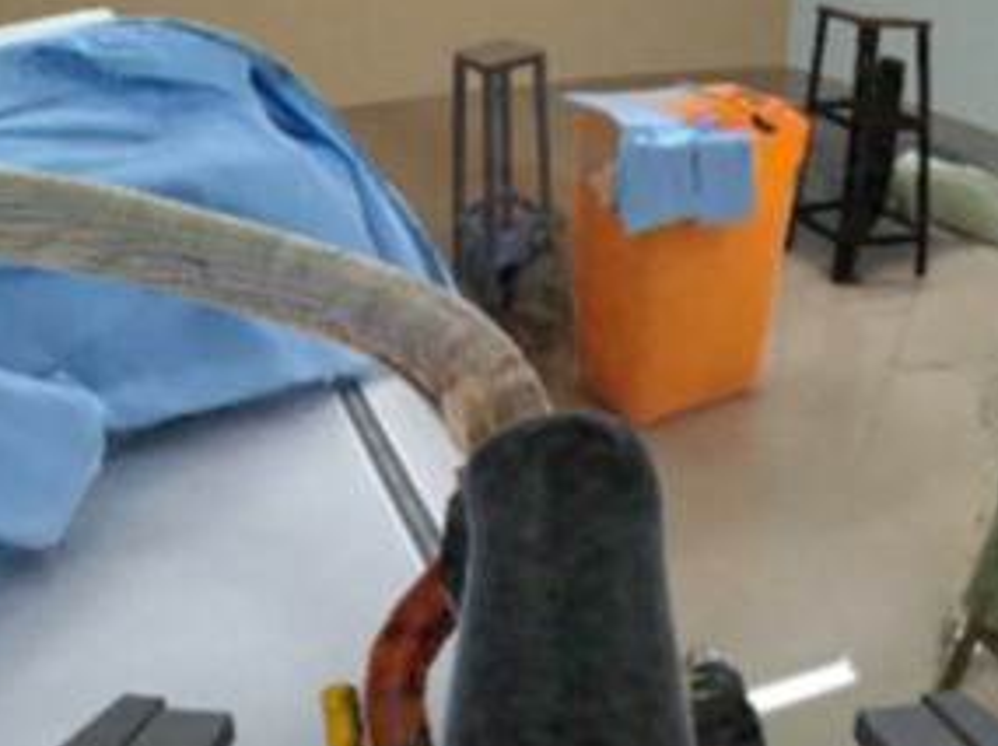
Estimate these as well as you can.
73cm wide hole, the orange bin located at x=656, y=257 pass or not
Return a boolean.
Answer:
true
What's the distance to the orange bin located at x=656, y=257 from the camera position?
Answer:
around 1798mm
